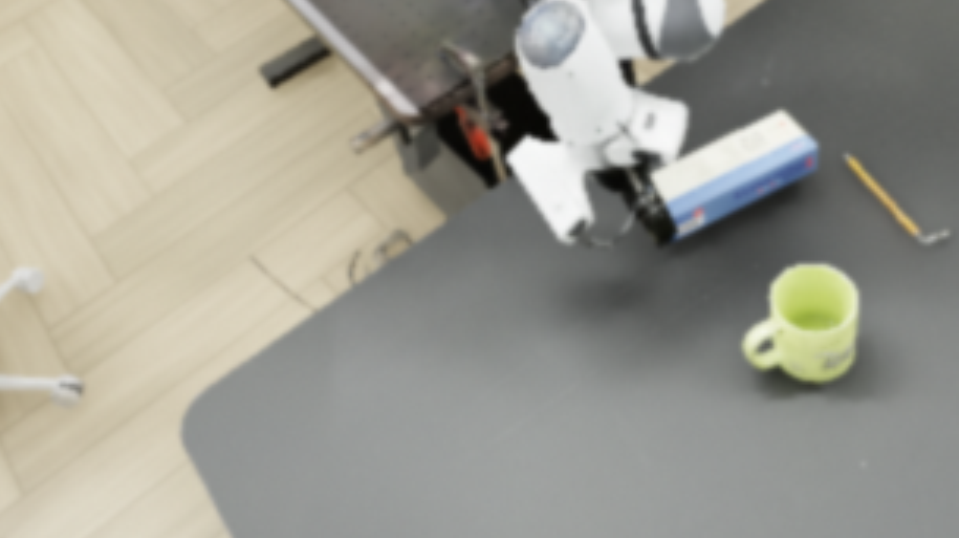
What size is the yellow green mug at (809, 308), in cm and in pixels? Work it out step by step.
Actual size ≈ 11.9 cm
Endpoints: (792, 373), (821, 264)
Apparent size = √((821 - 792)² + (373 - 264)²) = 113 px
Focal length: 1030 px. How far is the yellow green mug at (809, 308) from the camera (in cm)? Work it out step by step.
Depth = focal length · actual size / apparent size = 1030 · 11.9 / 113 = 108.5 cm
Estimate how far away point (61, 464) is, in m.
2.134
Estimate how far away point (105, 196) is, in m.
2.666
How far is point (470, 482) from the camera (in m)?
1.098
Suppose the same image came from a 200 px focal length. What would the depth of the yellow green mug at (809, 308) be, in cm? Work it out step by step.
Depth = focal length · actual size / apparent size = 200 · 11.9 / 113 = 21.1 cm
